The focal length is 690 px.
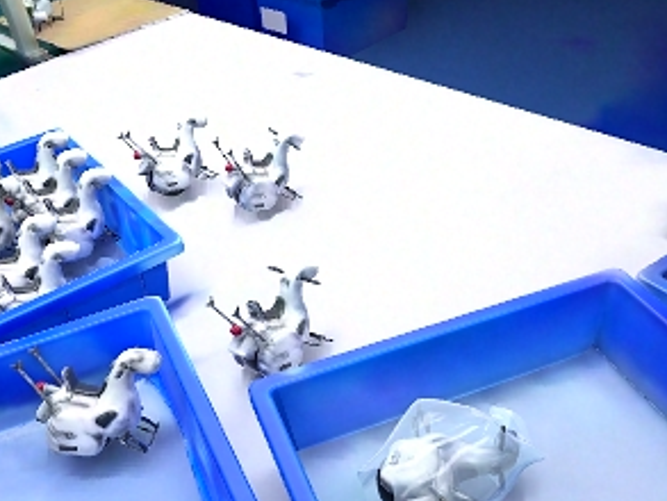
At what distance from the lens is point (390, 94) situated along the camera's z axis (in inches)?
48.44

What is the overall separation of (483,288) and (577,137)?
15.22 inches

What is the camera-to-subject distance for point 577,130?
3.566 feet

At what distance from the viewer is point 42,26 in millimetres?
1626

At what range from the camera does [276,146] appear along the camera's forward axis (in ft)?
3.08

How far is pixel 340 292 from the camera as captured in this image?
2.652 feet

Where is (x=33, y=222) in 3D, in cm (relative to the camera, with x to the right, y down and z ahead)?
(-34.5, -2.8, 78.6)

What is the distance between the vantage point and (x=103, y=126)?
1203 millimetres

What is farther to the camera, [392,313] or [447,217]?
[447,217]

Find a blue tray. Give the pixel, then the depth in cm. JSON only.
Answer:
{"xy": [319, 392], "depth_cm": 59.5}

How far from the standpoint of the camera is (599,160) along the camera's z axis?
1.01 meters

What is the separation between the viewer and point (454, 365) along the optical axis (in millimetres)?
640

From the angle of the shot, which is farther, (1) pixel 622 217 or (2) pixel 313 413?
(1) pixel 622 217

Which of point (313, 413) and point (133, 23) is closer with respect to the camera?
point (313, 413)

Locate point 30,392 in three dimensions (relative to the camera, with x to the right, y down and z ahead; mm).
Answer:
(-298, 141, 649)

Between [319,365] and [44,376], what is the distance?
0.910 feet

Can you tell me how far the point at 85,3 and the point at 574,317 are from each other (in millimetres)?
1499

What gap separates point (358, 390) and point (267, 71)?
87.3 centimetres
